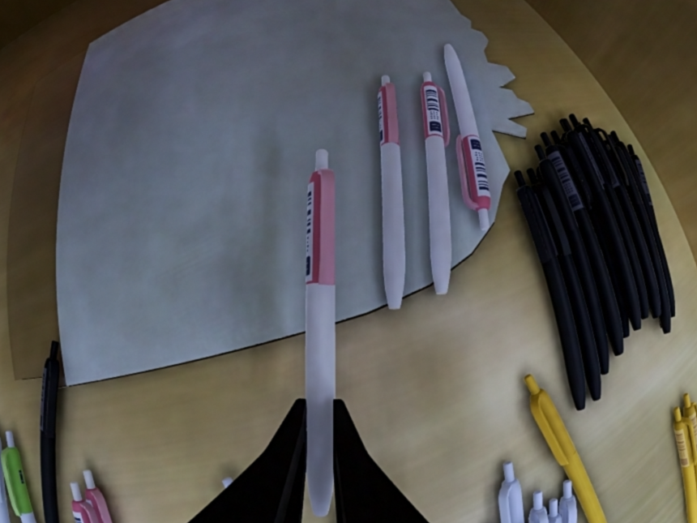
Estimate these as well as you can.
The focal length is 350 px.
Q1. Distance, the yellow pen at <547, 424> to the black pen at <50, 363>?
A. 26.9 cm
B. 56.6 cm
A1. A

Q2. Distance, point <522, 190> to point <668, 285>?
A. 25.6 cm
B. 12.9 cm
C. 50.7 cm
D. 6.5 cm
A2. B

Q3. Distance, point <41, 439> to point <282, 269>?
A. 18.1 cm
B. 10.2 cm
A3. A

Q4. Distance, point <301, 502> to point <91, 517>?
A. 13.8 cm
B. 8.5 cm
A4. A

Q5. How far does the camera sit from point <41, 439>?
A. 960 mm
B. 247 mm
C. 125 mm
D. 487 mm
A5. C

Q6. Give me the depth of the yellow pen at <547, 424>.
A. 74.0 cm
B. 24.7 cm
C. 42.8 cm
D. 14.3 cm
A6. D

